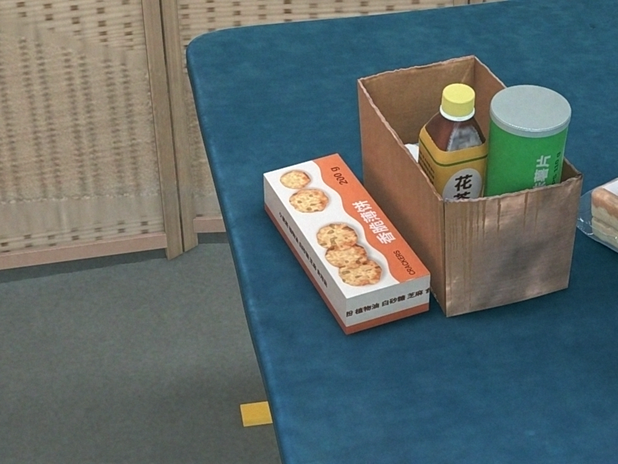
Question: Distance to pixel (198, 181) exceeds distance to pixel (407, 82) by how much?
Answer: 1.08 m.

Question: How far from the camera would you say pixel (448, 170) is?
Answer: 1.40 m.

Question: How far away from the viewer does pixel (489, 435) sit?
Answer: 1.32 m.

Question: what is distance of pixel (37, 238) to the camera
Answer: 2.59 m.

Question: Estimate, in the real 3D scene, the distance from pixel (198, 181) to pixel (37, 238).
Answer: 0.31 m.

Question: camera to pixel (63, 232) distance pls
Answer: 2.60 m.

